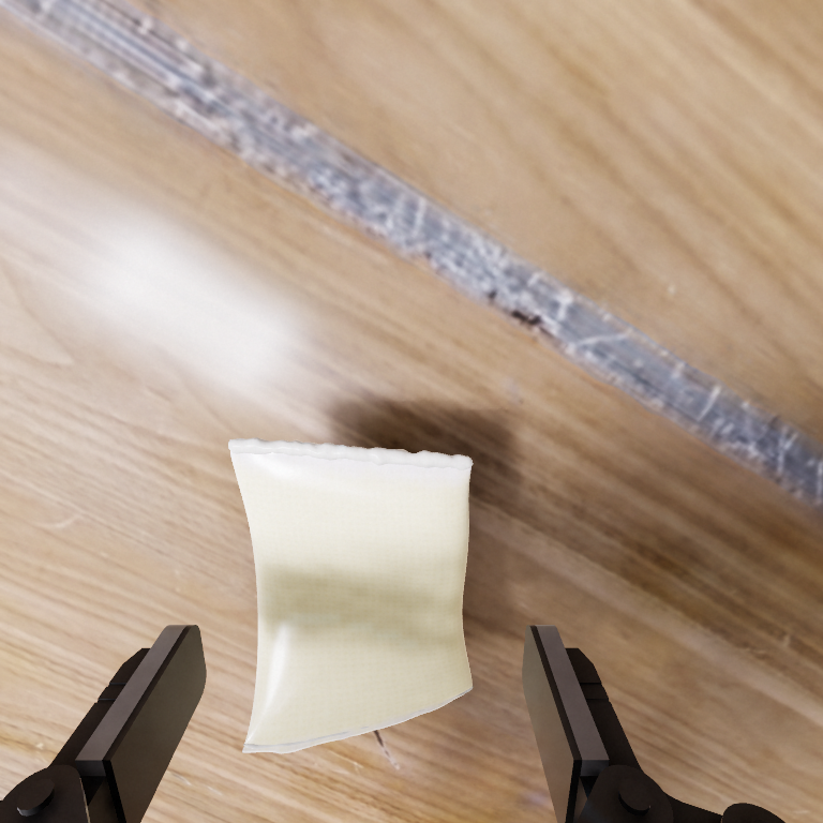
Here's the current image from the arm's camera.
To line the gripper up with the point at [204, 153], it needs to move 53 millimeters left.
Using the gripper's own axes, the move from the fingertips to the point at [604, 196] is 76 millimeters right, 119 millimeters up and 62 millimeters forward.
The axial distance from the jaws to the point at [315, 204] is 62 millimeters.
Ignoring sideways offset, the point at [204, 153] is ahead of the fingertips along the gripper's pointing direction by 62 millimeters.
To face the point at [315, 204] head-on, the hand should translate 19 millimeters left and 117 millimeters up.
